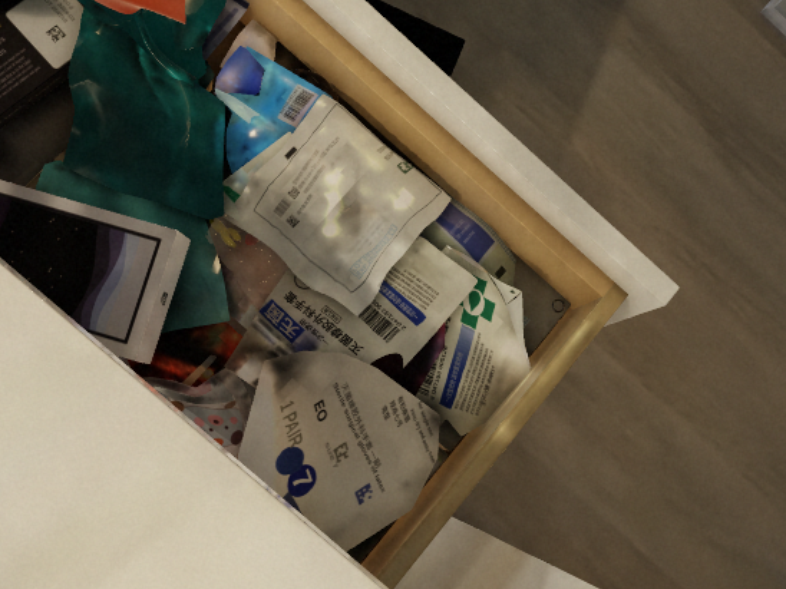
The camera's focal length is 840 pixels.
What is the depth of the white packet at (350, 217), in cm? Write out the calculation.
True span ≈ 12.4 cm
Edges: (275, 154), (399, 258)
Span in pixels = √((399 − 275)² + (258 − 154)²) = 162 px
Distance = focal length × true span ÷ span in pixels = 840 × 12.4 ÷ 162 = 64.3 cm
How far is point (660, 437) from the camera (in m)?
1.510
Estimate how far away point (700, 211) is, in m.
1.564
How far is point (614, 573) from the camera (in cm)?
147.2
